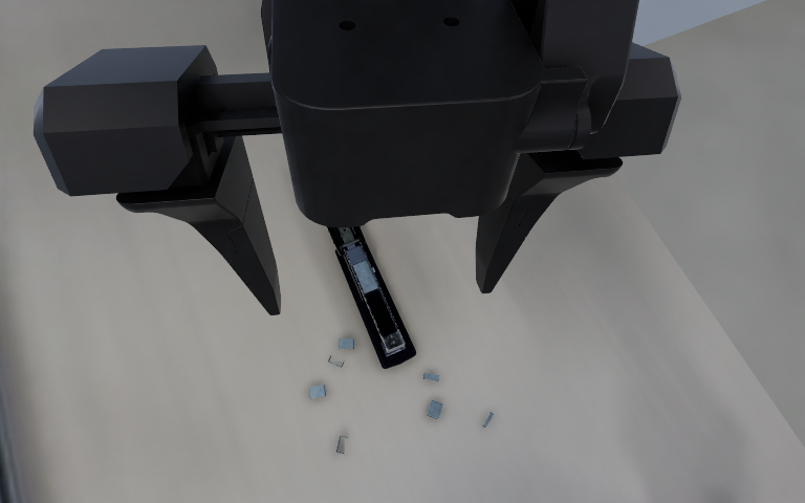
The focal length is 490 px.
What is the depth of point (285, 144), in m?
0.091
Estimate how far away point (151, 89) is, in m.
0.131
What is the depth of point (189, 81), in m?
0.143
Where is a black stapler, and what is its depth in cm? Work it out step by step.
Pixel: (378, 307)
Edge pixels: (354, 299), (385, 286)
Span in the image = sqrt((385 - 354)^2 + (299 - 286)^2) = 34 px
Physical span ≈ 3.0 cm
Depth = focal length * physical span / span in the image = 490 * 3.0 / 34 = 43.2 cm
